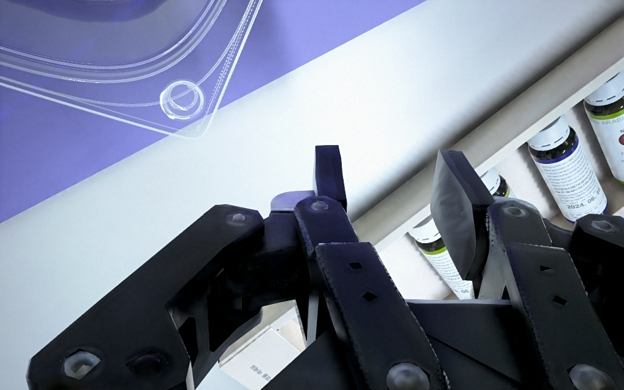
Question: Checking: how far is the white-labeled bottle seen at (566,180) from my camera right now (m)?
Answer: The camera is 0.292 metres from the white-labeled bottle seen at (566,180).

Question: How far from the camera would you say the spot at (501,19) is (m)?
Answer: Roughly 0.266 metres.

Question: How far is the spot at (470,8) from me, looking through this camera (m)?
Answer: Depth: 0.259 metres.

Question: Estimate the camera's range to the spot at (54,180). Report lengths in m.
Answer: 0.243 metres or so.

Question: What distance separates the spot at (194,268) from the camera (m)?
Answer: 0.105 metres, roughly.

